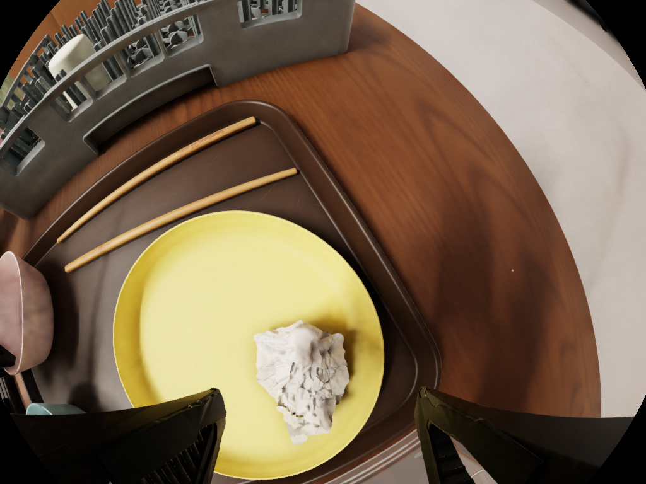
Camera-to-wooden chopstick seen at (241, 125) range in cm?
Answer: Looking through the camera, the wooden chopstick seen at (241, 125) is about 18.5 cm away.
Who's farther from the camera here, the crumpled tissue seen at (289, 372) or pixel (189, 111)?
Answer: Comparing how far the crumpled tissue seen at (289, 372) and pixel (189, 111) are from the camera, the farther is pixel (189, 111).
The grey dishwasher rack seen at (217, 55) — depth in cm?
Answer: Seen from the camera, the grey dishwasher rack seen at (217, 55) lies at a depth of 17.2 cm.
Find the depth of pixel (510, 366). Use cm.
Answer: Relative to the camera, pixel (510, 366) sits at a depth of 16.7 cm.
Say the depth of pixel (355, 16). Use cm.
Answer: The range from the camera to pixel (355, 16) is 27.6 cm.
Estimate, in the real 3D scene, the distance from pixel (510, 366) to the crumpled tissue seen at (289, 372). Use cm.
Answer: The segment joining pixel (510, 366) and the crumpled tissue seen at (289, 372) has a length of 20.9 cm.
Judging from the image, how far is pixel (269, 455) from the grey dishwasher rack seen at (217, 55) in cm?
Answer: The 3D distance between pixel (269, 455) and the grey dishwasher rack seen at (217, 55) comes to 33.7 cm.
